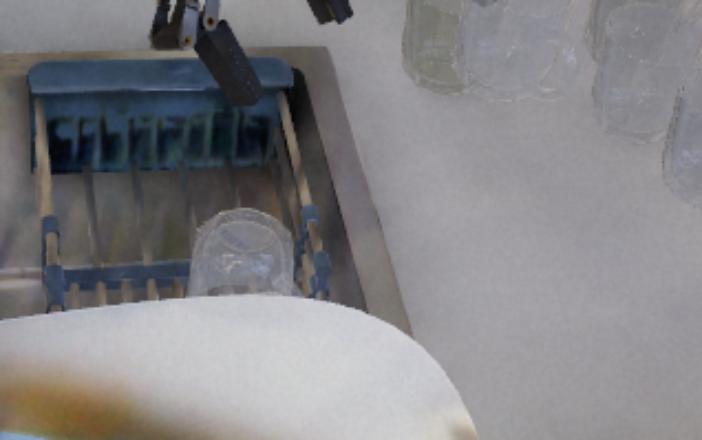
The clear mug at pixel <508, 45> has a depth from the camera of 110.5cm.
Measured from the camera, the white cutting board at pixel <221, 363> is 71.1cm away.
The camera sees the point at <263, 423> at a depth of 69.0cm.
